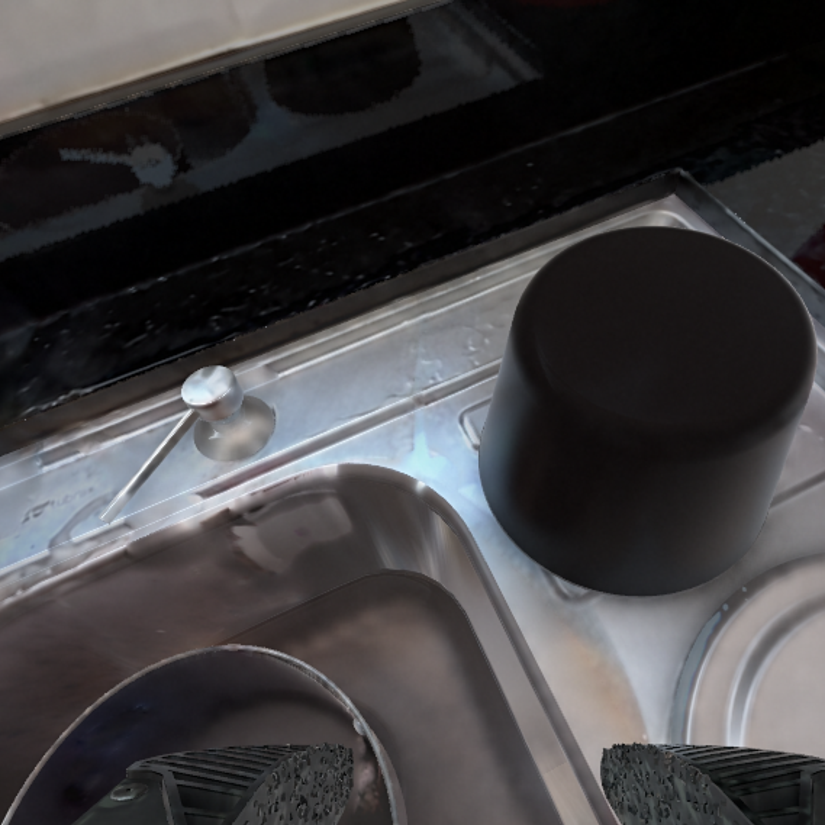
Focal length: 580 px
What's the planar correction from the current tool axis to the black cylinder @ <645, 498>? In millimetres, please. Right: 61 millimetres and up: 61 millimetres.
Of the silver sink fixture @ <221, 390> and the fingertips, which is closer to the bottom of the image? The fingertips.
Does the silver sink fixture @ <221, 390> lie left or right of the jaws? Left.
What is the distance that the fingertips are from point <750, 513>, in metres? ~0.141 metres.
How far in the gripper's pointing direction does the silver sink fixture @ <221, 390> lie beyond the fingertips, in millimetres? ~122 millimetres.
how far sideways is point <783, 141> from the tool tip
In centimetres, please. Right: 20.9 centimetres.
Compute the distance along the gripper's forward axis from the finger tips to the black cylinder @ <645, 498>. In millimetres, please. ~45 millimetres.
